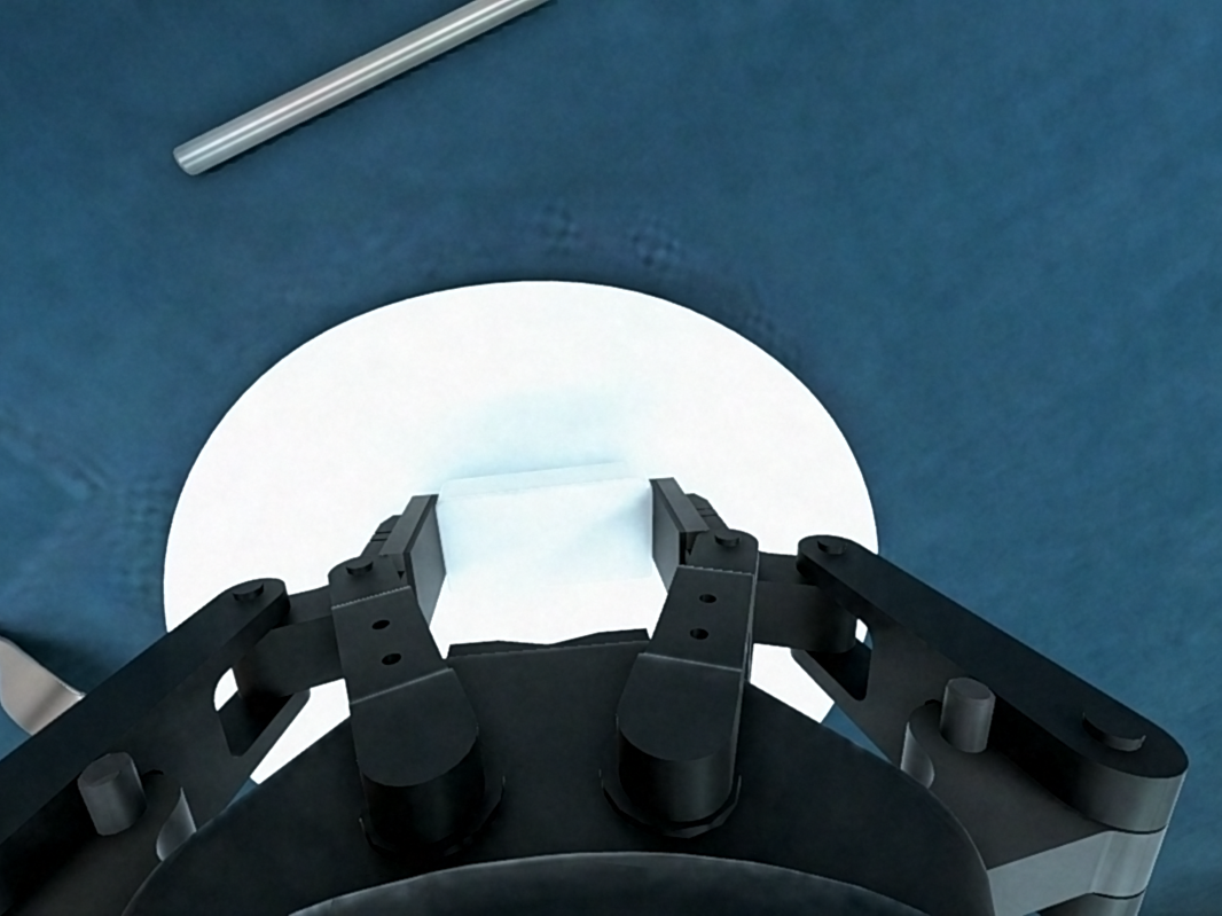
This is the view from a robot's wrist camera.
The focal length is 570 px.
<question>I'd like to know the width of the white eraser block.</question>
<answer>1.3 in.</answer>
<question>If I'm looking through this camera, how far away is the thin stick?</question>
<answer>5.0 in.</answer>
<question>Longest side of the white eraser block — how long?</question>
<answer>2.2 in.</answer>
